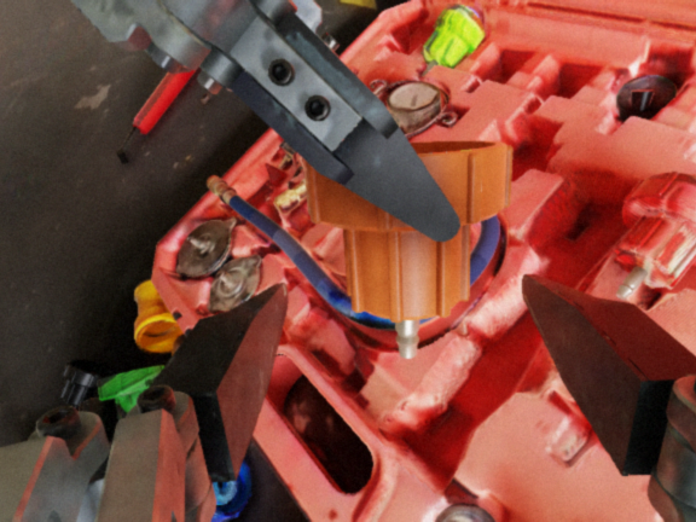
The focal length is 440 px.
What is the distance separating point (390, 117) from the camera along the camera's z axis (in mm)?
95

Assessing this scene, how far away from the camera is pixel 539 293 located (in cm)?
11.5

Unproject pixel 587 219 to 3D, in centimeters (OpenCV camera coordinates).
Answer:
(18.7, -3.3, 34.2)

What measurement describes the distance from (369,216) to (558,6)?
15.98 inches

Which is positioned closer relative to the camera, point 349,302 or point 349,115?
point 349,115

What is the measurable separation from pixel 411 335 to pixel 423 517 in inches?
6.90

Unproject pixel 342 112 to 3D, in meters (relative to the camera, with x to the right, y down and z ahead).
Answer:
(-0.001, -0.031, 0.094)

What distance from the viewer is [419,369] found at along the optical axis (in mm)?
311

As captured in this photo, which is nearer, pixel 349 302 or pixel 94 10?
pixel 94 10

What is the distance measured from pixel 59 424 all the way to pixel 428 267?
94 millimetres

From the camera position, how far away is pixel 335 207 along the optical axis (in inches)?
4.69

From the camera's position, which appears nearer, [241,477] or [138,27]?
[138,27]

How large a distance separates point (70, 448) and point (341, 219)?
0.076 metres

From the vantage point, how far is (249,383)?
93 mm

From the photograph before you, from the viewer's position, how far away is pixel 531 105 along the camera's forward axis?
1.282 ft

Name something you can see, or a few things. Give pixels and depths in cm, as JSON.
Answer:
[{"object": "red adapter", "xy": [656, 256], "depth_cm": 25.4}, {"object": "lime green adapter", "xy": [465, 36], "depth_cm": 45.1}]

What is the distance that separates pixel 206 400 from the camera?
0.249 feet

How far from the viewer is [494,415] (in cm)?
27.7
